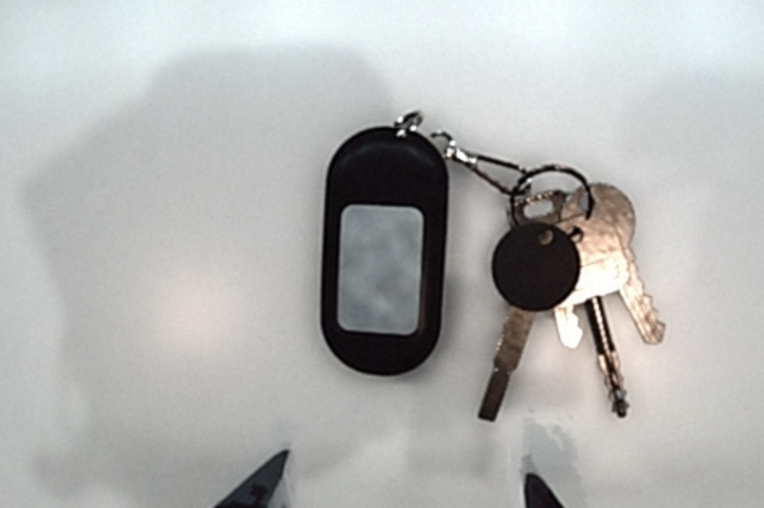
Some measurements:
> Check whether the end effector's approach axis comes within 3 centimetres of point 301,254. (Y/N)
N
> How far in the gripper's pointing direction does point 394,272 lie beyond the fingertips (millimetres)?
57 millimetres
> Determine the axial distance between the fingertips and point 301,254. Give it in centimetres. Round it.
7 centimetres
